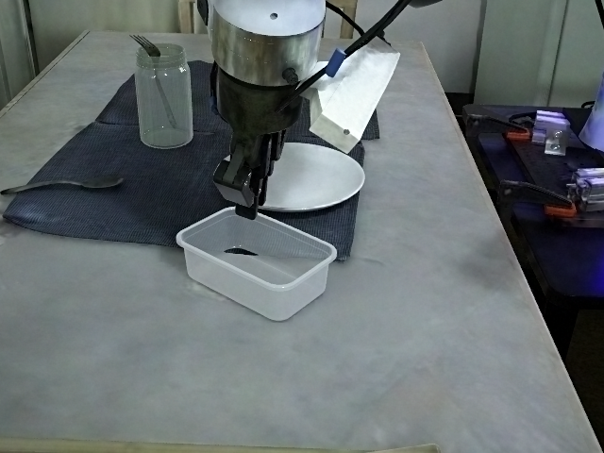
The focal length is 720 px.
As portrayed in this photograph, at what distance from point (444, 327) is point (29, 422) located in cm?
39.0

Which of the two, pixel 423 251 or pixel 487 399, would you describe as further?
pixel 423 251

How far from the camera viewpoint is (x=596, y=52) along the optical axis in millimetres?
2302

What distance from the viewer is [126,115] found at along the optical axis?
1.165m

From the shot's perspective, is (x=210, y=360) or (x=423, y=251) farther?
(x=423, y=251)

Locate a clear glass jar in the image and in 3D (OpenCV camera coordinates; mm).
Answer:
(167, 101), at (-190, -177, 1016)

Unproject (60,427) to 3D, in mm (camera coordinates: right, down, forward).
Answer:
(-196, 164, 585)

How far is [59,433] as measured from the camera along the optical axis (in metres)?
0.580

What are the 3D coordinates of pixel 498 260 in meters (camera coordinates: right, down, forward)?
(0.226, 0.040, 0.823)

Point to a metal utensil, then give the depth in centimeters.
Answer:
(93,184), 94.1 centimeters

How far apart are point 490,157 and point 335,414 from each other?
2.098 feet

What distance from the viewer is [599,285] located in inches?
32.38

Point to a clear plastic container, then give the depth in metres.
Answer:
(299, 266), 0.781 metres

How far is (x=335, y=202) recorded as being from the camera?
87.5 cm

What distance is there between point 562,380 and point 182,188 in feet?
1.742

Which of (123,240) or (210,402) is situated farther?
(123,240)

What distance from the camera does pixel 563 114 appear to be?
1.138 meters

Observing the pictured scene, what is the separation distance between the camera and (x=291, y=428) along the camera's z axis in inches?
23.27

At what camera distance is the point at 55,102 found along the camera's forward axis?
1214 millimetres

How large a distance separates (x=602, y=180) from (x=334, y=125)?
0.538 metres
